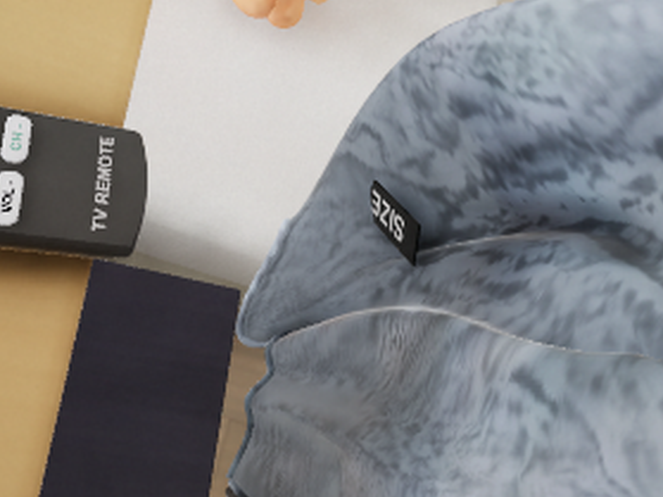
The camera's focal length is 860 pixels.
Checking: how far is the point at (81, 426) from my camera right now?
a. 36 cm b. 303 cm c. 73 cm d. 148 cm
c.

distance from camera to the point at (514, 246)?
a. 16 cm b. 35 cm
b.

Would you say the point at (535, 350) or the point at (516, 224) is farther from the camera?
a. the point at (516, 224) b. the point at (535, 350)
a.

